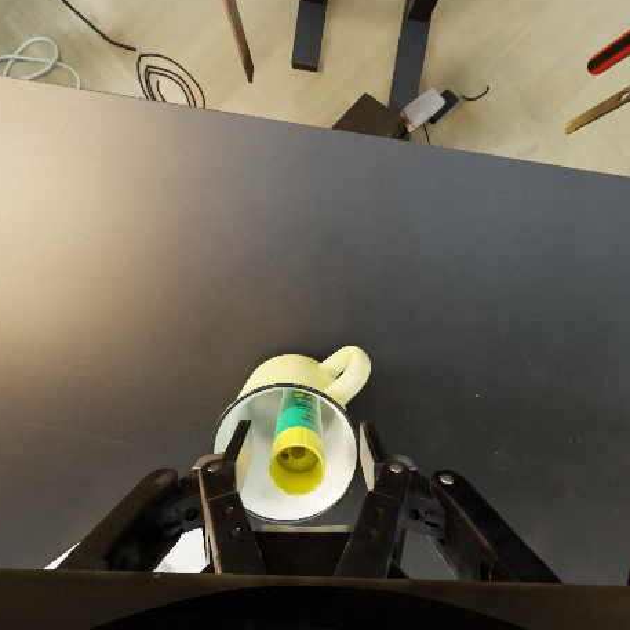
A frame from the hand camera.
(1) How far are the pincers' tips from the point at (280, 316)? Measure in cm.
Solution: My estimate: 11.8 cm.
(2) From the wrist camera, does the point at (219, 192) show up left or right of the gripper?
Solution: Going by the photo, left.
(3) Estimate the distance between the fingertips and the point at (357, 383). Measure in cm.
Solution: Close to 4.8 cm.
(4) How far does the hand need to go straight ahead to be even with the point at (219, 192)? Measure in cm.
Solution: Roughly 10.5 cm.
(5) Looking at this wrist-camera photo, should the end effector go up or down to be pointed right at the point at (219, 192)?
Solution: The gripper should go up.
